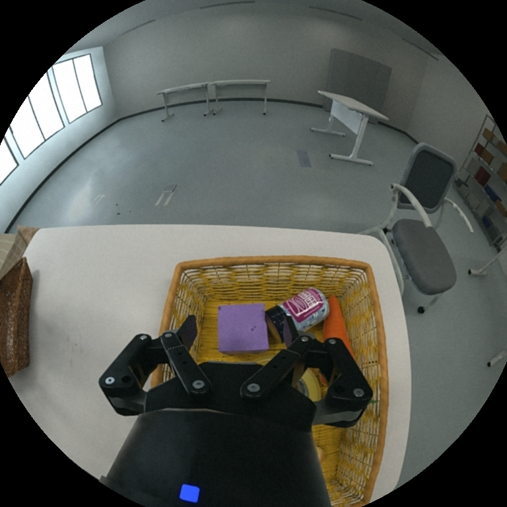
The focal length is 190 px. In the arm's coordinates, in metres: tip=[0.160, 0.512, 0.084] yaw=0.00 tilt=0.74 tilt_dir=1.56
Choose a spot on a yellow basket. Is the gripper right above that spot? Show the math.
Yellow basket: at (208, 340)
Spot straight below the gripper: (242, 328)
Error right in the image ≈ -0.053 m
Error up in the image ≈ -0.009 m
Image right, in the arm's axes = (cos(yaw), sin(yaw)) = (cos(0.00), sin(0.00)) = (1.000, 0.000)
Image up, in the arm's axes = (-sin(yaw), cos(yaw)) = (0.000, 1.000)
Move = error right × image right + error up × image up = -0.053 × (1.000, 0.000) + (-0.009) × (0.000, 1.000) = (-0.053, -0.009) m
Target = tip + move = (0.160, 0.512) + (-0.053, -0.009) = (0.107, 0.503) m
Distance to move = √((-0.053)² + (-0.009)²) = 0.054 m
Lined up (within 0.02 m)? 0.054 ≥ 0.02, so no
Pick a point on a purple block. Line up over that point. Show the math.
Purple block: at (233, 335)
Spot straight below the gripper: (242, 328)
Error right in the image ≈ -0.010 m
Error up in the image ≈ -0.008 m
Image right, in the arm's axes = (cos(yaw), sin(yaw)) = (cos(0.00), sin(0.00)) = (1.000, 0.000)
Image up, in the arm's axes = (-sin(yaw), cos(yaw)) = (0.000, 1.000)
Move = error right × image right + error up × image up = -0.010 × (1.000, 0.000) + (-0.008) × (0.000, 1.000) = (-0.010, -0.008) m
Target = tip + move = (0.160, 0.512) + (-0.010, -0.008) = (0.150, 0.504) m
Distance to move = √((-0.010)² + (-0.008)²) = 0.013 m
Lined up before the move (within 0.02 m)? 0.013 < 0.02, so yes
